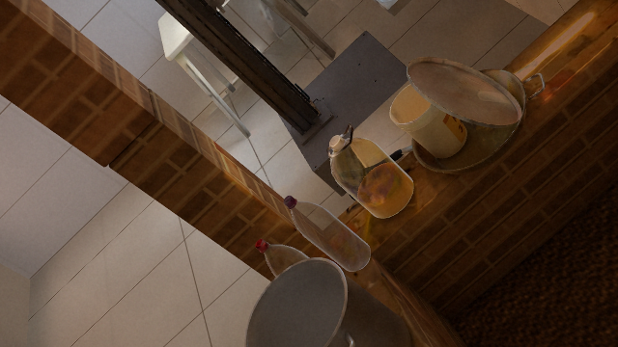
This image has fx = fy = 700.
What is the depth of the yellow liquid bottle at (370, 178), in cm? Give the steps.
True span ≈ 16.2 cm
Edge pixels: (352, 197), (391, 158)
Apparent span = √((391 - 352)² + (197 - 158)²) = 55 px
Depth = focal length · true span / apparent span = 700 · 16.2 / 55 = 206.2 cm
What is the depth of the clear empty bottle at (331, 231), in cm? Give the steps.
True span ≈ 9.8 cm
Edge pixels: (318, 248), (340, 220)
Apparent span = √((340 - 318)² + (248 - 220)²) = 36 px
Depth = focal length · true span / apparent span = 700 · 9.8 / 36 = 190.6 cm
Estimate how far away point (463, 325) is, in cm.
228.3
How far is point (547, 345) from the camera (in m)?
2.064
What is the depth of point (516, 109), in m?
2.008
